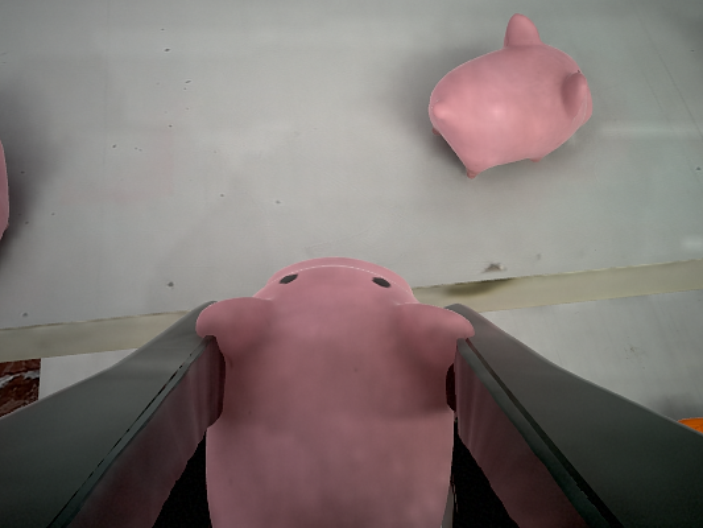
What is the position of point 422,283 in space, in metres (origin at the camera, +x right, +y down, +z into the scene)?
(0.018, 0.005, 0.199)

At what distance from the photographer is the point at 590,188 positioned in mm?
219

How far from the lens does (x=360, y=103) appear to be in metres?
0.233

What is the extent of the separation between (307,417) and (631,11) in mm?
219

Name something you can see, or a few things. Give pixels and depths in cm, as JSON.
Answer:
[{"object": "pink toy", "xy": [532, 110], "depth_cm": 20.4}]

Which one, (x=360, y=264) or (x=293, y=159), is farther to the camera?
(x=293, y=159)

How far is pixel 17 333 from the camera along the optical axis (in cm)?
18.8

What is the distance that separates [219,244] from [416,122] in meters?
0.068

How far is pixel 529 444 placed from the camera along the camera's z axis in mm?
60

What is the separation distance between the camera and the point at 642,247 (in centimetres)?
20.8

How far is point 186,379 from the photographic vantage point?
77 millimetres

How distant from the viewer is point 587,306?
53.4cm

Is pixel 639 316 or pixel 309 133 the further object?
pixel 639 316

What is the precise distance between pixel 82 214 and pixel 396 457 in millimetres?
141

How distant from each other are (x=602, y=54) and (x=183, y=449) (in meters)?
0.212

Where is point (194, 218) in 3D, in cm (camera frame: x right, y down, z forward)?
(-4.1, -1.2, 20.7)

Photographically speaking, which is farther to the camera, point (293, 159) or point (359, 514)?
point (293, 159)

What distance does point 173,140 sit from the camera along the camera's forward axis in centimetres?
22.1
